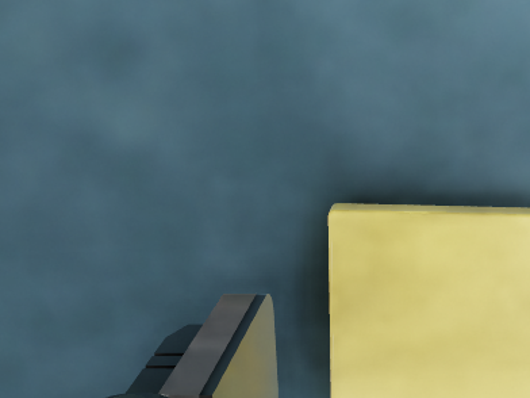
Sideways and up-down adjustment to point the claw at the point at (139,282)?
Answer:
5.2 centimetres to the left, then 0.6 centimetres up
How far left/right must the TCP travel to sit in line with the yellow square block?
Answer:
0.8 centimetres to the left
How much approach distance remains between the fingertips and the yellow square block?
Answer:
1.1 centimetres
What is the projected distance from the fingertips to the point at (139,282) along the approach direction?
Answer:
1.6 centimetres
